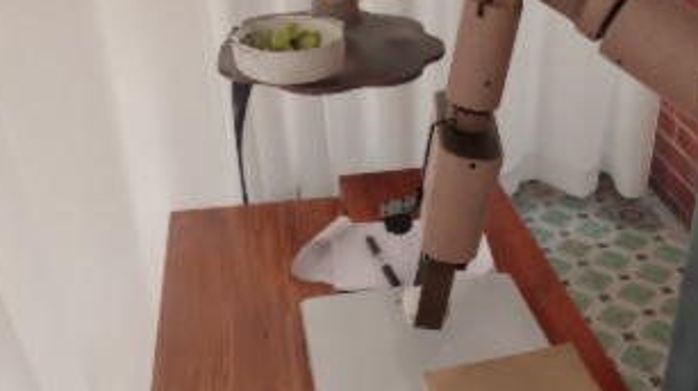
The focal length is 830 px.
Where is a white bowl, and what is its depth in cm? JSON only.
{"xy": [271, 71], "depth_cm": 121.7}
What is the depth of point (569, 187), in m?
2.090
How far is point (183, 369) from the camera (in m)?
0.913
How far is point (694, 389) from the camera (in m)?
1.195
